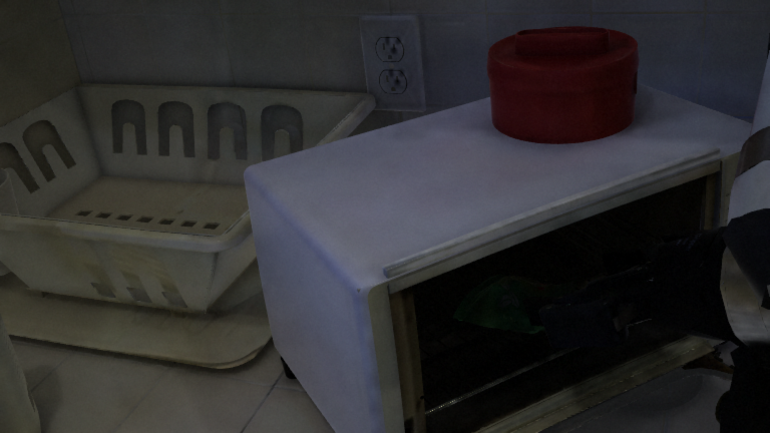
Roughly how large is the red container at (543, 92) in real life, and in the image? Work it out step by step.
Real span ~ 11.5 cm
Edge pixels: (490, 90), (636, 80)
Span in the image = sqrt((636 - 490)**2 + (90 - 80)**2) = 146 px
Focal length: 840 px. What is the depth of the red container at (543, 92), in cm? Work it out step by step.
Distance from the camera = focal length * real span / span in the image = 840 * 11.5 / 146 = 66.2 cm
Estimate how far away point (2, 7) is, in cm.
102.6
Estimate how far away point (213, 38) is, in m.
1.054
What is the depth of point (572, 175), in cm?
61.6
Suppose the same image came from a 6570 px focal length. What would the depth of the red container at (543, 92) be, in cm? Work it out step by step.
Distance from the camera = focal length * real span / span in the image = 6570 * 11.5 / 146 = 517.5 cm
